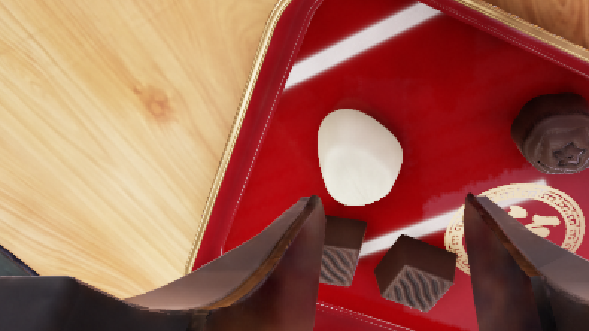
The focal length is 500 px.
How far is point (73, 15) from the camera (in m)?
0.163
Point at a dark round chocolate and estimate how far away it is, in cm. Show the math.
Position in the image: (547, 133)
Endpoints: (530, 162), (588, 104)
Span in pixels = √((588 − 530)² + (162 − 104)²) = 82 px
Physical span ≈ 2.6 cm
Distance = focal length × physical span ÷ span in pixels = 500 × 2.6 ÷ 82 = 15.9 cm
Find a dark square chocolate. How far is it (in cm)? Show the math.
Position in the image: (415, 284)
Endpoints: (381, 261), (450, 287)
Span in pixels = √((450 − 381)² + (287 − 261)²) = 74 px
Physical span ≈ 3.1 cm
Distance = focal length × physical span ÷ span in pixels = 500 × 3.1 ÷ 74 = 20.9 cm
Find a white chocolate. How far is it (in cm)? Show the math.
Position in the image: (346, 169)
Endpoints: (360, 111), (360, 205)
Span in pixels = 205 − 111 = 94 px
Physical span ≈ 3.3 cm
Distance = focal length × physical span ÷ span in pixels = 500 × 3.3 ÷ 94 = 17.6 cm
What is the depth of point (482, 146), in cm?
18.0
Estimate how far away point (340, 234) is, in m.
0.197
